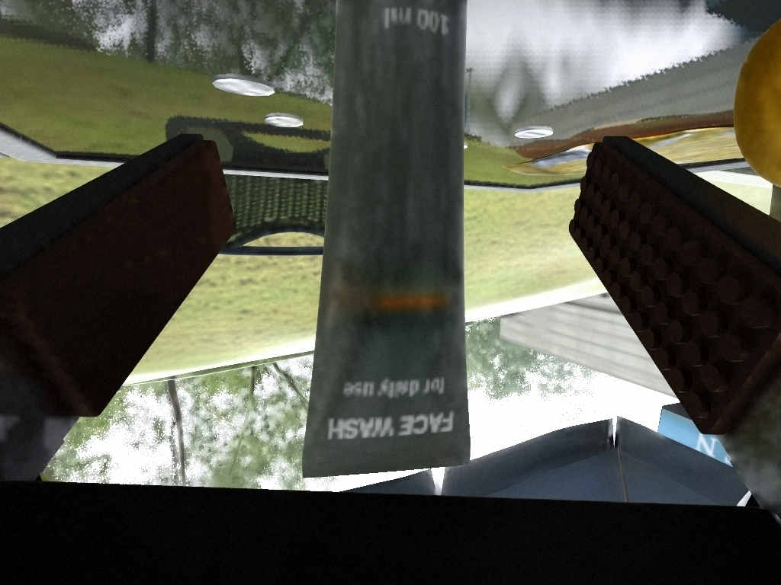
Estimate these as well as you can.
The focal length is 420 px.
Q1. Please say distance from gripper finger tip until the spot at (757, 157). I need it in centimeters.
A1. about 10.8 centimeters

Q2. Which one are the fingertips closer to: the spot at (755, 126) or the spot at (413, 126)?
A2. the spot at (413, 126)

